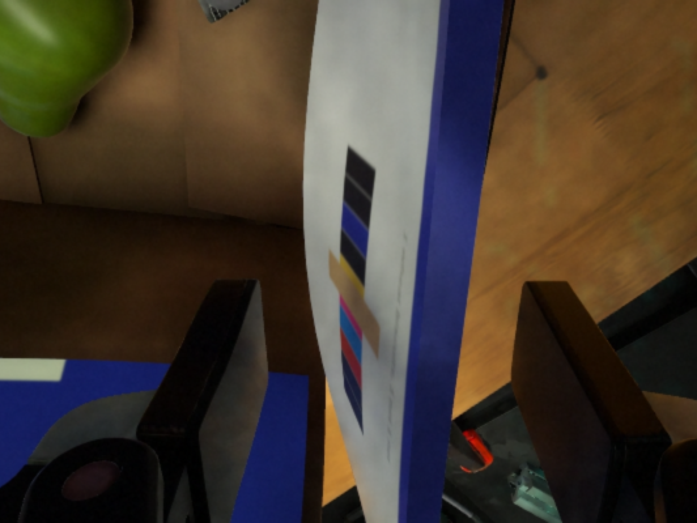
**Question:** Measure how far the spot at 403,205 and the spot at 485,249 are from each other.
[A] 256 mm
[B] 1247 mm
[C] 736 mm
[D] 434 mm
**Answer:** [A]

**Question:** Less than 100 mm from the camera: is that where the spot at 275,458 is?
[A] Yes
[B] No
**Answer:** [B]

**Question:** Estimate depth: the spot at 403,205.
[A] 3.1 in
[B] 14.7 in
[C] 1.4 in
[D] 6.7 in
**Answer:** [A]

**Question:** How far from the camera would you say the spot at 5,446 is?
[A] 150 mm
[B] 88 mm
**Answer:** [A]

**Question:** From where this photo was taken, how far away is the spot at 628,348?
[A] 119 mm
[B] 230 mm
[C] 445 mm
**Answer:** [C]

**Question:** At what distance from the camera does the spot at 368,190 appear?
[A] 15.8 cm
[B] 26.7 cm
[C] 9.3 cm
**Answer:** [C]

